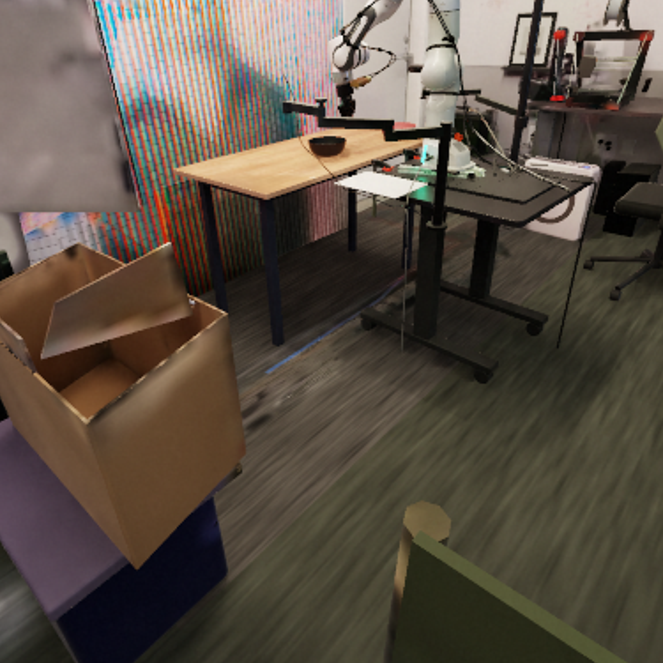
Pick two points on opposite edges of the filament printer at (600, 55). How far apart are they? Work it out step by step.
True size ≈ 49.9 cm
Opposite edges: (555, 41), (641, 68)
Size in pixels = √((641 − 555)² + (68 − 41)²) = 90 px
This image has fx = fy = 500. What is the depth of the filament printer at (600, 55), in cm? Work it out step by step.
Depth = focal length × true size ÷ size in pixels = 500 × 49.9 ÷ 90 = 277.2 cm
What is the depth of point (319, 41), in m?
2.837
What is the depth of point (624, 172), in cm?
303.5
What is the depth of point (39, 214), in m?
2.009
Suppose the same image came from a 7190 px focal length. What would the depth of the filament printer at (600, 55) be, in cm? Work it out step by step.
Depth = focal length × true size ÷ size in pixels = 7190 × 49.9 ÷ 90 = 3986.5 cm
